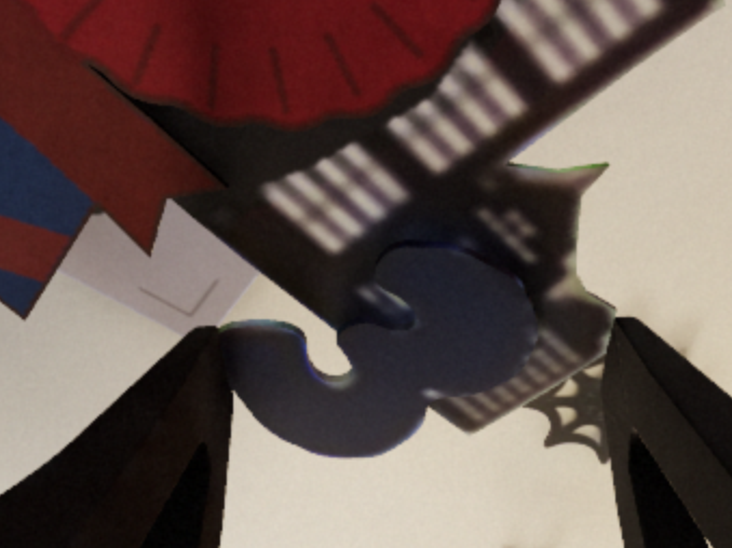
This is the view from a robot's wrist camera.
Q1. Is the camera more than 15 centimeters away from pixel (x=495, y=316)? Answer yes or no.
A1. no

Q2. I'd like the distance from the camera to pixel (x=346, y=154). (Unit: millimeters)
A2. The camera is 94 millimeters from pixel (x=346, y=154).

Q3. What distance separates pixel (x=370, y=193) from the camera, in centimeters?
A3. 9.7 centimeters, roughly.

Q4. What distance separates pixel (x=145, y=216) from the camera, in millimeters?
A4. Approximately 99 millimeters.

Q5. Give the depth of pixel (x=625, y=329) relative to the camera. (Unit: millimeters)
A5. 101 millimeters from the camera.

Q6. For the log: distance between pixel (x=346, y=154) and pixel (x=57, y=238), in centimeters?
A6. Best guess: 3.6 centimeters.

